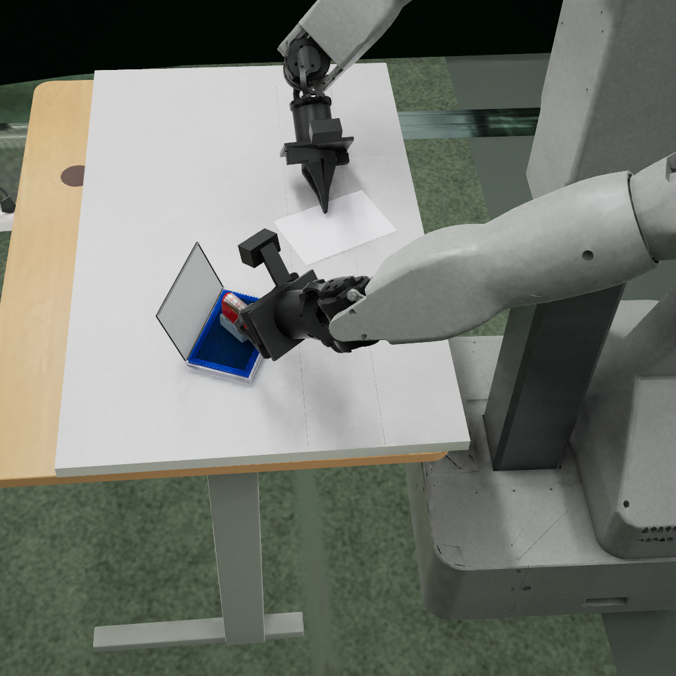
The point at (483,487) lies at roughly 1.76 m from the camera.
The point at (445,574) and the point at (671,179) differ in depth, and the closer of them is the point at (671,179).
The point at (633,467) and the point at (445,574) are 0.35 m apart.
